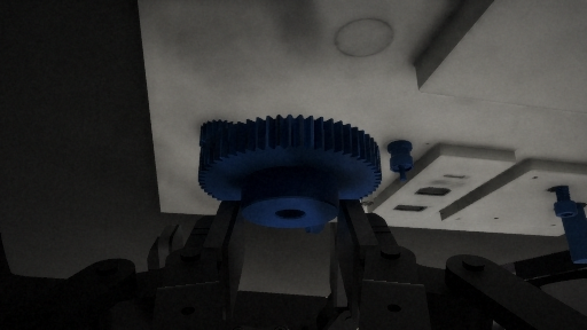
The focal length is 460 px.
<question>Is the gripper to the left of the small blue bolt at pixel (563, 207) in the image? (Y/N)</question>
<answer>Y</answer>
<question>Along the tool's pointing axis, how far past the tip is the small blue bolt at pixel (563, 207)?</question>
<answer>0.139 m</answer>
